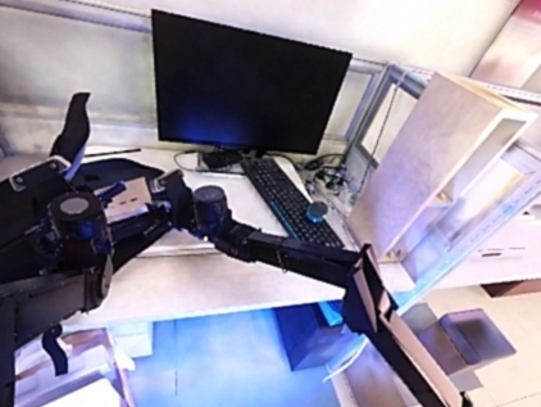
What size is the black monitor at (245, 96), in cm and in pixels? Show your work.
Physical size ~ 54.0 cm
Edge pixels: (155, 76), (330, 115)
Apparent size = sqrt((330 - 155)**2 + (115 - 76)**2) = 179 px
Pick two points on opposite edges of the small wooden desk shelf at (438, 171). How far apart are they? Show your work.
Physical size ~ 23.3 cm
Edge pixels: (398, 133), (463, 194)
Apparent size = sqrt((463 - 398)**2 + (194 - 133)**2) = 89 px
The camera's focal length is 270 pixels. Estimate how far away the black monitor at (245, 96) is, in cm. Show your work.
Depth = focal length * physical size / apparent size = 270 * 54.0 / 179 = 81.5 cm
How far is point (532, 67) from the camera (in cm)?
112.4
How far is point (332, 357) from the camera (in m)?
1.292
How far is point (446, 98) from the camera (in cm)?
62.7
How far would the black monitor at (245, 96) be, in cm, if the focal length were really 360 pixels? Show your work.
Depth = focal length * physical size / apparent size = 360 * 54.0 / 179 = 108.6 cm
